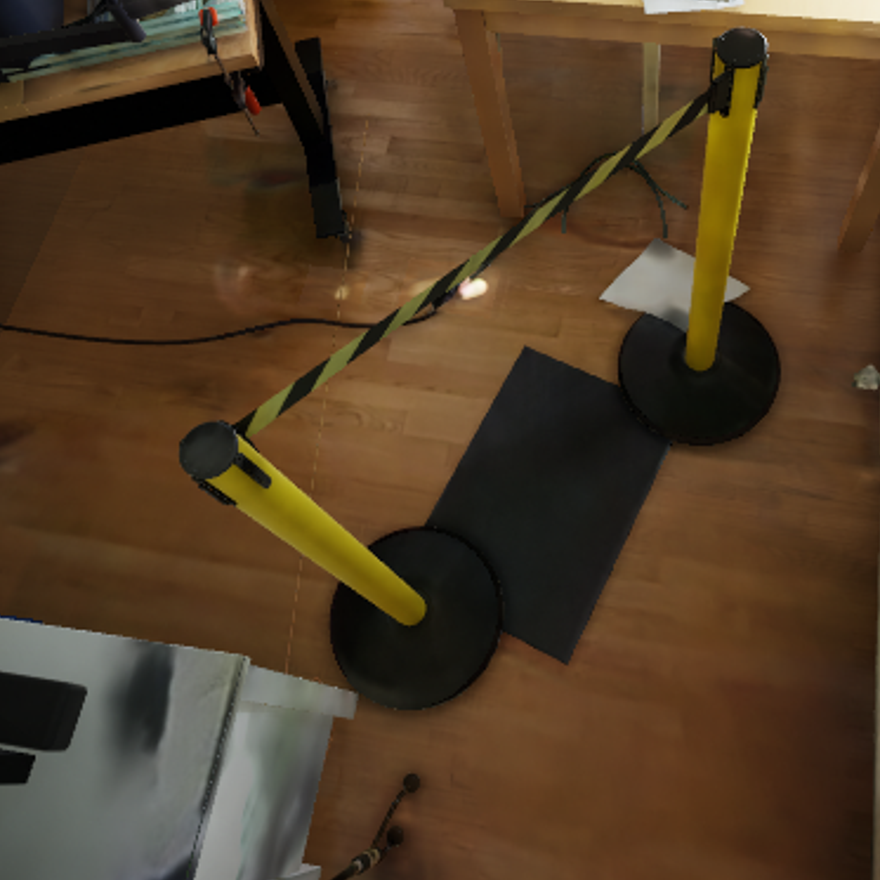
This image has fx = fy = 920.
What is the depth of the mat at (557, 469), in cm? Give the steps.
Real span ≈ 49.8 cm
Edge pixels: (500, 586), (603, 379)
Apparent span = sqrt((603 - 500)^2 + (586 - 379)^2) = 231 px
Depth = focal length * real span / apparent span = 920 * 49.8 / 231 = 198.3 cm
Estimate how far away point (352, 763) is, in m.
1.78
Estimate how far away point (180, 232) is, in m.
2.34
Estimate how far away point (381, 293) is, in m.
2.22
